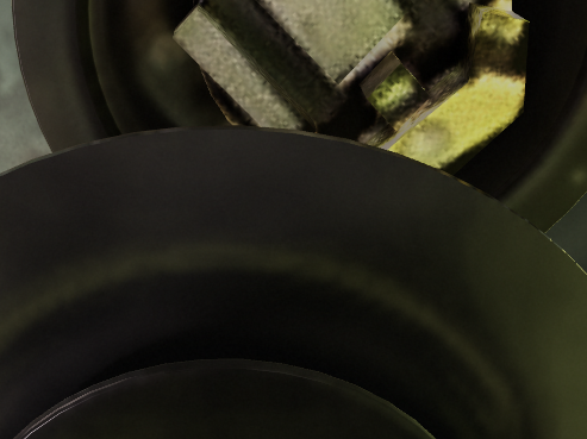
Is the distance from the camera to the spot at pixel (263, 397) smaller than the distance from the camera to the spot at pixel (535, 144)?
yes

Can you measure the spot at pixel (132, 438) to the spot at pixel (493, 250) in meters? Leave out the unit.
0.043

Work out how far the spot at pixel (463, 406) is from the camera's viewpoint. I need it in meters. Leave out the unit.
0.106

Not the pixel distance, the real one: how far is the spot at pixel (535, 144) from the spot at pixel (463, 406) in meters? Leave out the unit.
0.074

What depth does the camera see the spot at pixel (310, 220) at in meters? Leave out the unit.
0.094

Depth estimate for the spot at pixel (185, 376), please. I need it in meters. Leave out the unit.
0.092

